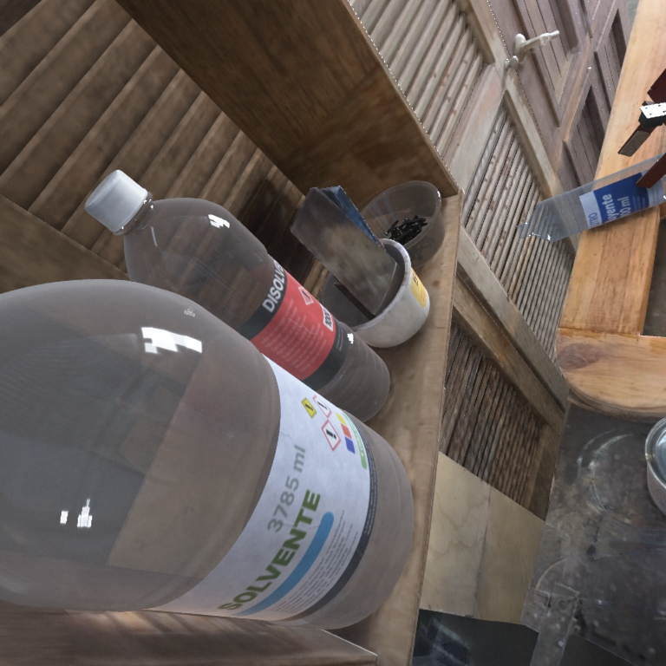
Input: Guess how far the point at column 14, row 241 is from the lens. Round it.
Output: about 35 cm
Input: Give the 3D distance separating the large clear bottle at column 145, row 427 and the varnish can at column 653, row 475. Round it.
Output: about 52 cm
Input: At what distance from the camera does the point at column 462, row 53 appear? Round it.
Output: about 82 cm
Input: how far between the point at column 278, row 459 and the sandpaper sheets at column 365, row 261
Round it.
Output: about 21 cm
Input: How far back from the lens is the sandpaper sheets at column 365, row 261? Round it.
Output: about 35 cm
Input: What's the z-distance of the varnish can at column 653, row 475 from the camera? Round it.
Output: about 43 cm
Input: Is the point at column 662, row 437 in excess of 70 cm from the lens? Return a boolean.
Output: false
